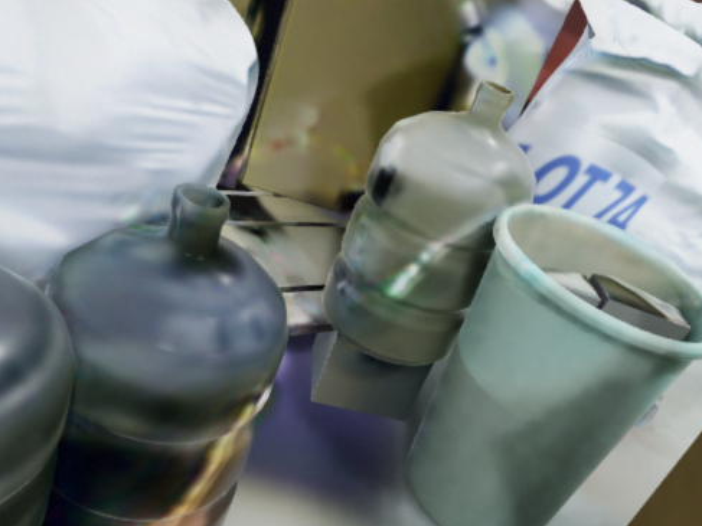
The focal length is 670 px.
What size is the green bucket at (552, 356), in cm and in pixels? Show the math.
True size ≈ 57.3 cm
Opposite edges: (409, 486), (645, 243)
Apparent size = sqrt((645 - 409)^2 + (486 - 243)^2) = 339 px
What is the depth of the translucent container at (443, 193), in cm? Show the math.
True size ≈ 48.9 cm
Opposite edges: (359, 350), (502, 86)
Apparent size = sqrt((502 - 359)^2 + (350 - 86)^2) = 300 px
Distance = focal length * true size / apparent size = 670 * 48.9 / 300 = 109.2 cm
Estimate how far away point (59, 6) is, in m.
0.733
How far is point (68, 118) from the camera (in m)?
0.698
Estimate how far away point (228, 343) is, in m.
0.692
